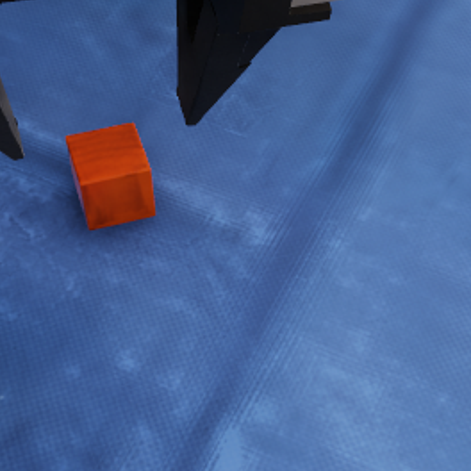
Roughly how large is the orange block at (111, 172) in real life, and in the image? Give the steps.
Physical size ≈ 3.4 cm
Edges: (101, 128), (123, 222)
Size in pixels = √((123 - 101)² + (222 - 128)²) = 97 px
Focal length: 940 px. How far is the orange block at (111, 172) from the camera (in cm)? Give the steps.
Distance = focal length · physical size / size in pixels = 940 · 3.4 / 97 = 32.9 cm
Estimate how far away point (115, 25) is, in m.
0.403
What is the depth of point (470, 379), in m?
0.317
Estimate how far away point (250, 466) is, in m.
0.296
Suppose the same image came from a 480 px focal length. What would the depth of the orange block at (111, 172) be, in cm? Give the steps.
Distance = focal length · physical size / size in pixels = 480 · 3.4 / 97 = 16.8 cm
